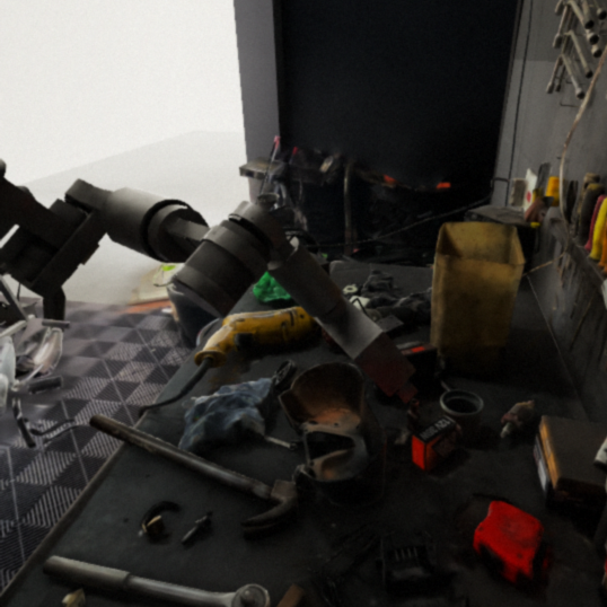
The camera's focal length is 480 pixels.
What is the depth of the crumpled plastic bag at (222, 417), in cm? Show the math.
Physical size ≈ 12.6 cm
Opposite edges: (185, 426), (271, 406)
Size in the image = √((271 - 185)² + (426 - 406)²) = 88 px
Distance = focal length · physical size / size in the image = 480 · 12.6 / 88 = 68.7 cm
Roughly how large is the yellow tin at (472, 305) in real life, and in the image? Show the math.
Physical size ≈ 28.5 cm
Opposite edges: (463, 372), (485, 222)
Size in the image = √((485 - 463)² + (372 - 222)²) = 152 px
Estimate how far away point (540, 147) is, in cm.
120.7
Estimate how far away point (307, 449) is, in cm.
62.2
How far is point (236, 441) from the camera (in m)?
0.670
